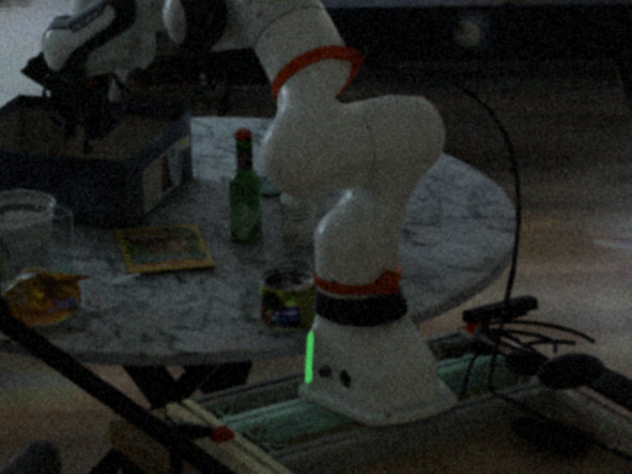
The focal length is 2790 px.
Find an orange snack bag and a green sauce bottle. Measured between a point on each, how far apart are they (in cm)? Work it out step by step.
Orange snack bag: at (53, 292), depth ≈ 398.1 cm
Green sauce bottle: at (240, 222), depth ≈ 427.5 cm
Gap across the image ≈ 29.2 cm
Depth gap = 427.5 - 398.1 = 29.4 cm
Total distance = sqrt(gap across the image^2 + depth gap^2) = sqrt(29.2^2 + 29.4^2) = 41.4 cm
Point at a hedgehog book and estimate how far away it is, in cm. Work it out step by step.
Position in the image: (181, 257)
Opposite edges: (121, 253), (207, 246)
Size in pixels = sqrt((207 - 121)^2 + (253 - 246)^2) = 86 px
True size ≈ 13.2 cm
Depth = focal length * true size / size in pixels = 2790 * 13.2 / 86 = 428.2 cm
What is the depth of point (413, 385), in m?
3.629
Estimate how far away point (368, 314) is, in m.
3.634
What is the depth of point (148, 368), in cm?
443.6
